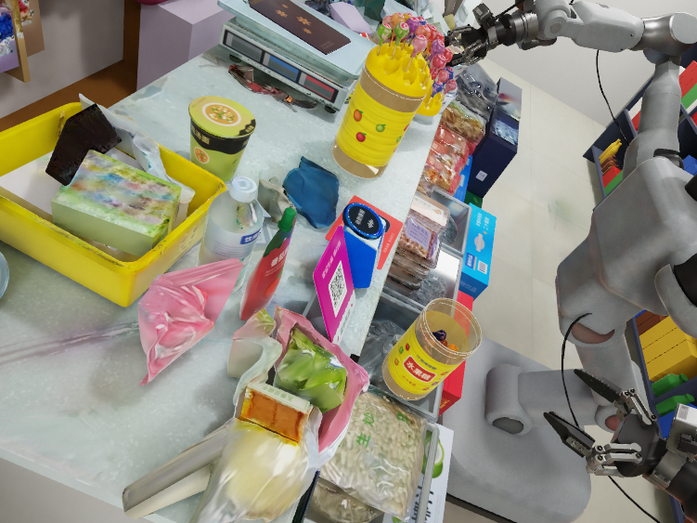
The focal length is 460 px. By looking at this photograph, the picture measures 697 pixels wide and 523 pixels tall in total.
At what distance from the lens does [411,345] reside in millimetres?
955

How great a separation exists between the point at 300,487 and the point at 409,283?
2.528ft

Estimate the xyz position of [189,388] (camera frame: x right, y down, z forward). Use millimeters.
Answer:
(-196, 159, 592)

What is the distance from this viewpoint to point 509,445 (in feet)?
4.76

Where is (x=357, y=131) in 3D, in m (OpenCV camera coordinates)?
(0.021, -0.263, 0.934)

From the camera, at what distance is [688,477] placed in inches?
18.68

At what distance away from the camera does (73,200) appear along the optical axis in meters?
0.55

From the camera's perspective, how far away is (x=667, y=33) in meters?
1.06

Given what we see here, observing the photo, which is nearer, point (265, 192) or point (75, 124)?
point (75, 124)

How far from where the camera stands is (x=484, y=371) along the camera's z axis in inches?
63.66

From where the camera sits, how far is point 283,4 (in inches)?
45.48

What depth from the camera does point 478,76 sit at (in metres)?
2.32

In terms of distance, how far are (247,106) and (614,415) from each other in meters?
1.30

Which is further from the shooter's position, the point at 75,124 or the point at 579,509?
the point at 579,509

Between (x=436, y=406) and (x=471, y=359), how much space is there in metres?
0.61

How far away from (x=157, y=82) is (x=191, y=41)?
1076 mm

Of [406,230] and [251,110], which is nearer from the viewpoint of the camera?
[251,110]
